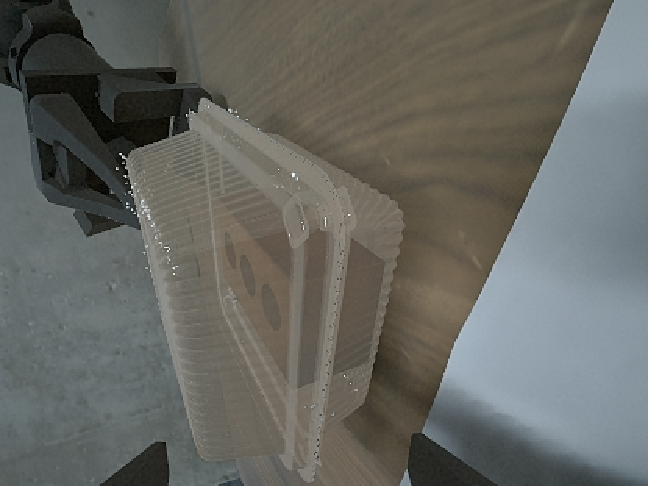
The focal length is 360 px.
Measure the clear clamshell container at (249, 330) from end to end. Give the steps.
Real size ~ 12.4 cm
Edge pixels: (203, 459), (277, 134)
Size in the image = sqrt((277 - 203)**2 + (459 - 134)**2) = 333 px
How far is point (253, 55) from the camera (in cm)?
21.2
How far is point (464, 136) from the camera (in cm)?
9.8
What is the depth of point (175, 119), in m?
0.27
